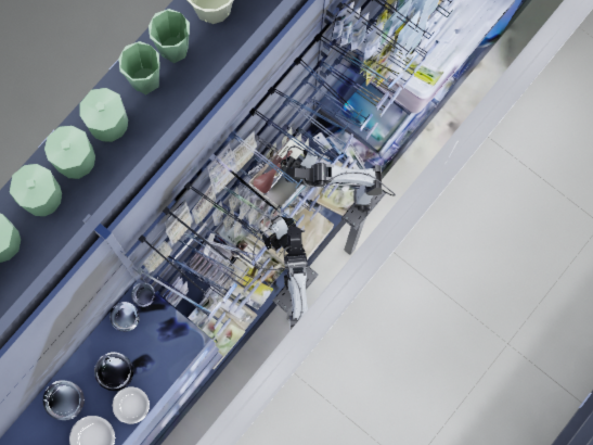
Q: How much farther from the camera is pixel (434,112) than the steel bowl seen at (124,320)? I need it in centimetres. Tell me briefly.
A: Close to 109 cm.
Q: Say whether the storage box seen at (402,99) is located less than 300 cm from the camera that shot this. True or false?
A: False.
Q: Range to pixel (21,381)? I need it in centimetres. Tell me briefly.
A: Roughly 418 cm.
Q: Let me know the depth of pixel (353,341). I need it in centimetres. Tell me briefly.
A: 551 cm or so.
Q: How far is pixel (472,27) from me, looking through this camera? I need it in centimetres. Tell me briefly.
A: Estimated at 508 cm.
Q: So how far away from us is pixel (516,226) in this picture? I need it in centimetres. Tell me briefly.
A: Maybe 565 cm.
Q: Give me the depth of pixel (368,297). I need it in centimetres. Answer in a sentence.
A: I'd say 556 cm.
